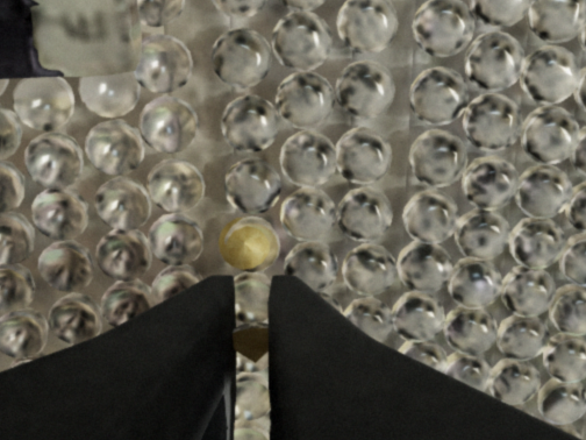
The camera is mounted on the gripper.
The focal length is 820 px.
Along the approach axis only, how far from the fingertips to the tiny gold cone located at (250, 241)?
It's 0.6 cm.

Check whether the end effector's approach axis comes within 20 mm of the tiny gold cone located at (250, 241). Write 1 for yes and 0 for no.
1

